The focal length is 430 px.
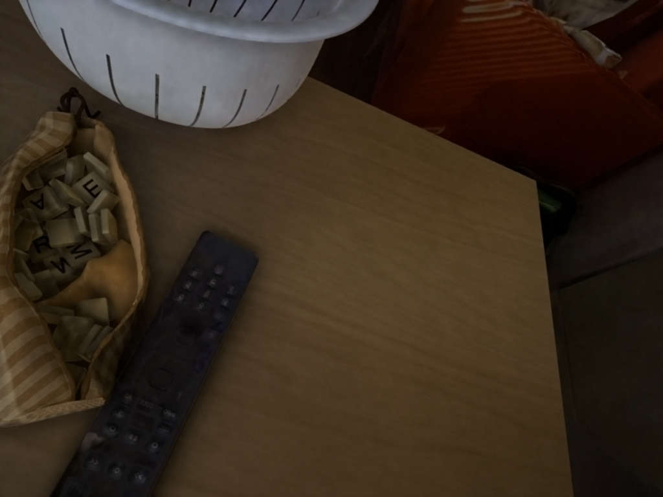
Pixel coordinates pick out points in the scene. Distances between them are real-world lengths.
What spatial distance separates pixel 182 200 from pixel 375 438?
23.0 centimetres

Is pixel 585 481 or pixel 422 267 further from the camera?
pixel 585 481

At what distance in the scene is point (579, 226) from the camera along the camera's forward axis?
1406mm

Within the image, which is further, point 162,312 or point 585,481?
point 585,481

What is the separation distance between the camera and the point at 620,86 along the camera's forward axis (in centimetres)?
105.5

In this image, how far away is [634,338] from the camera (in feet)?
3.906

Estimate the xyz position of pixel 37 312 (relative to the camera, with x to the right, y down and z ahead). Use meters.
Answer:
(-0.154, 0.033, 0.228)

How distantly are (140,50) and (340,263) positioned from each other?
0.210 meters

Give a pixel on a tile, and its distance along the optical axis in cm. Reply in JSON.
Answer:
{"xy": [105, 219], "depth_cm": 28.8}

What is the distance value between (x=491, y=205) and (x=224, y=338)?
13.00 inches

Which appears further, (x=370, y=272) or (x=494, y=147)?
(x=494, y=147)

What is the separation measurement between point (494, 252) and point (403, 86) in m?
0.869

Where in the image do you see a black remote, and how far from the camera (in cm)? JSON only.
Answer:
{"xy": [164, 368], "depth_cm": 26.0}

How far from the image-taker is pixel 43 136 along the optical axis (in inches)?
10.57

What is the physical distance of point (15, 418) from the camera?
211 mm

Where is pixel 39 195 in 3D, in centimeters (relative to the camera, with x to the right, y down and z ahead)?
(-18.7, -3.4, 27.8)

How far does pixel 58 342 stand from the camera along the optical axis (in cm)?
24.6

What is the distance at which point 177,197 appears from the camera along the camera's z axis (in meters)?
0.340

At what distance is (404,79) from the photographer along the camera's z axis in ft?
3.846
